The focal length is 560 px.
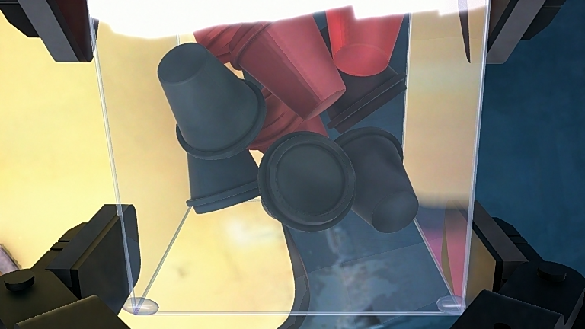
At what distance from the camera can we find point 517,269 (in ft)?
0.356

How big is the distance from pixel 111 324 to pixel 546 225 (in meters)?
0.263

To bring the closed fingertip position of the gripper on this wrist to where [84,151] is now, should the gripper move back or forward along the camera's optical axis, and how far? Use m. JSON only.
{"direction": "forward", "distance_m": 0.131}

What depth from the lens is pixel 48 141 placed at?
28.7 centimetres

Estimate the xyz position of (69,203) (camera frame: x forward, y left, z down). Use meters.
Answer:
(0.295, 0.117, 0.021)

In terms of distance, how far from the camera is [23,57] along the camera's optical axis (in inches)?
10.85

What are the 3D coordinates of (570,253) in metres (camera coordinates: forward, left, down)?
(0.297, -0.147, 0.047)

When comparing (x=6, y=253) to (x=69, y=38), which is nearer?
(x=69, y=38)

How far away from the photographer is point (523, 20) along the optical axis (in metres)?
0.108

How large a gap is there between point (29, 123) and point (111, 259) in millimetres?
185

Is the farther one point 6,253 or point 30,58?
point 6,253

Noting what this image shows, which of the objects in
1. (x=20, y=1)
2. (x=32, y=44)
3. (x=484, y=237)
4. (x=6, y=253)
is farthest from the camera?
(x=6, y=253)

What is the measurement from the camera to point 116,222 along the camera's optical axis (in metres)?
0.132

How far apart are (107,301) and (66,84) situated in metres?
0.181

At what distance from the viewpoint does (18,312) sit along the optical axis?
0.310 ft

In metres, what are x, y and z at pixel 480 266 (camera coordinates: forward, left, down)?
(0.123, -0.041, 0.022)

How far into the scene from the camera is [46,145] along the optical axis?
0.287m

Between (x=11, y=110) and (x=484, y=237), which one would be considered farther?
(x=11, y=110)

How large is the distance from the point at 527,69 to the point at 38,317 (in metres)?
0.251

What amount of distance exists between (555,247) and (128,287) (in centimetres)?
23.7

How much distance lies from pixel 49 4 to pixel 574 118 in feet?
0.833

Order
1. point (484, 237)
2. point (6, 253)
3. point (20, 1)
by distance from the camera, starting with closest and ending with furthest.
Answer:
point (20, 1) → point (484, 237) → point (6, 253)

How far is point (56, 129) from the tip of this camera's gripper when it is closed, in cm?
17.9

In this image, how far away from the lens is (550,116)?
0.278m

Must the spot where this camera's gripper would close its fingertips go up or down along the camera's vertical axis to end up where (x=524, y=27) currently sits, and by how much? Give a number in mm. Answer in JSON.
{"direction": "up", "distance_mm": 44}

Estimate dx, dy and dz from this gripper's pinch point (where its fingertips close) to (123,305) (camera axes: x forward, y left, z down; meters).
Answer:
(-0.018, 0.041, 0.017)

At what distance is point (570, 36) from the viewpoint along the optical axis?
0.267 metres
